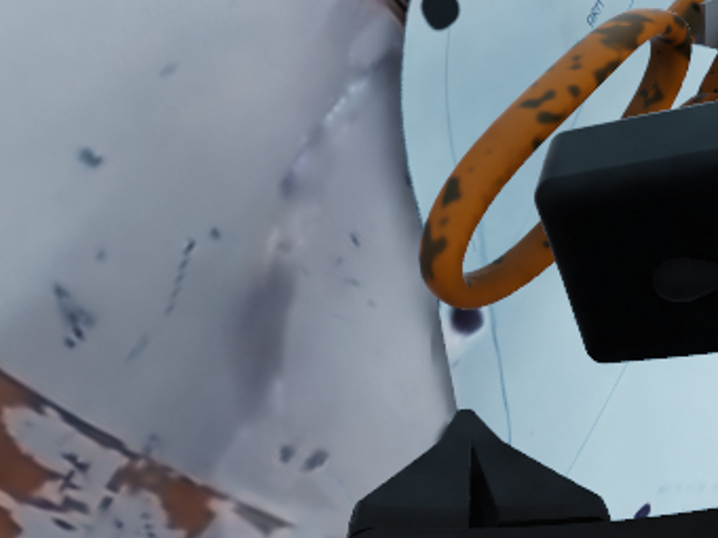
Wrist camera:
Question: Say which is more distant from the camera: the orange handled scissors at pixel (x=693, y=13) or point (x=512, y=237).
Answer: point (x=512, y=237)

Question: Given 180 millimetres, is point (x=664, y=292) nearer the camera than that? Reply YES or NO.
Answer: YES

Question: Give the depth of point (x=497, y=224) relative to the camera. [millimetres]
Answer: 210 millimetres

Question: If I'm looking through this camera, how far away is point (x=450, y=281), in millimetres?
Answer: 114 millimetres

